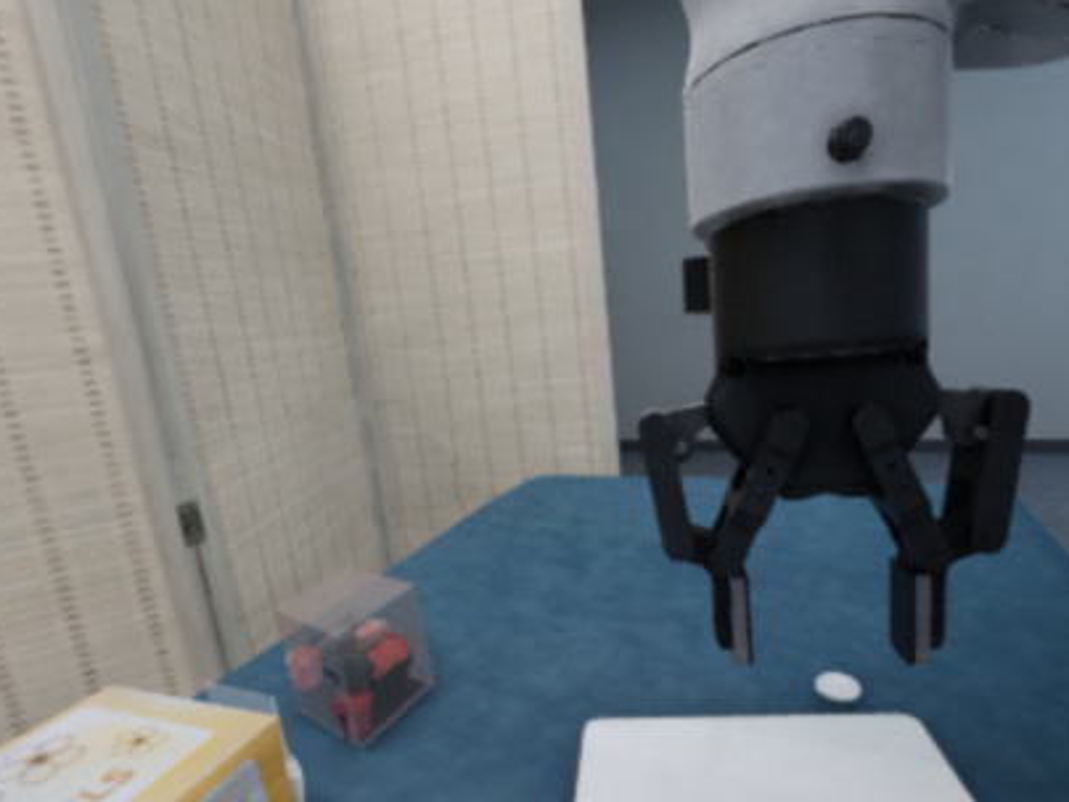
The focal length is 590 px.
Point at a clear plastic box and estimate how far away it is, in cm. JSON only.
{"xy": [334, 623], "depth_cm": 40.3}
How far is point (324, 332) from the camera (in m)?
1.04
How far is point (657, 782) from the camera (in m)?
0.35
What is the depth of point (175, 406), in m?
0.69
